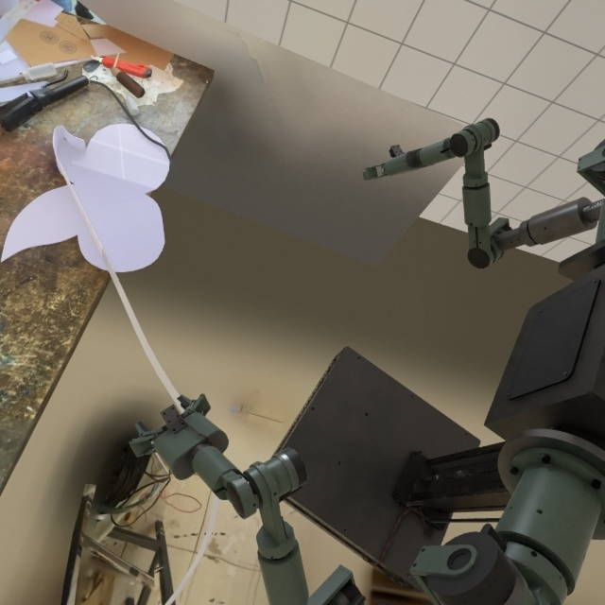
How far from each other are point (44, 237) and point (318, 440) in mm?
967

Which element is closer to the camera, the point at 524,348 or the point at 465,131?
the point at 524,348

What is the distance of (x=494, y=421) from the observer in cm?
74.8

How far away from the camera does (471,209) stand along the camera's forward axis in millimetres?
1129

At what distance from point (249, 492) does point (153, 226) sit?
842 millimetres

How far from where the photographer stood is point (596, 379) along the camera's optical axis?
59.0 cm

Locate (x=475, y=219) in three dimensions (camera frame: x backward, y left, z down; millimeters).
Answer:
(-1139, -416, -199)

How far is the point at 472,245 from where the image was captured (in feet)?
3.965

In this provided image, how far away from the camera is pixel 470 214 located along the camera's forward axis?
1.138 metres

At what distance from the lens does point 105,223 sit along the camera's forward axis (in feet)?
4.009

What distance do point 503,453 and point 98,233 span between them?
1043 millimetres

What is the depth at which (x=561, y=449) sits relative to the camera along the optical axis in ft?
1.945

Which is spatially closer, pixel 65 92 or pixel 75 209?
pixel 75 209

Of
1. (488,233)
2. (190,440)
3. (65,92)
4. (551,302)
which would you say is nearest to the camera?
(190,440)

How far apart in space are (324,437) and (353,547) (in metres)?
0.353

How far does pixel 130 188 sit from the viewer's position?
1285 mm

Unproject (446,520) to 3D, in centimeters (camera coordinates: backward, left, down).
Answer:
(-134.8, -41.2, 62.2)
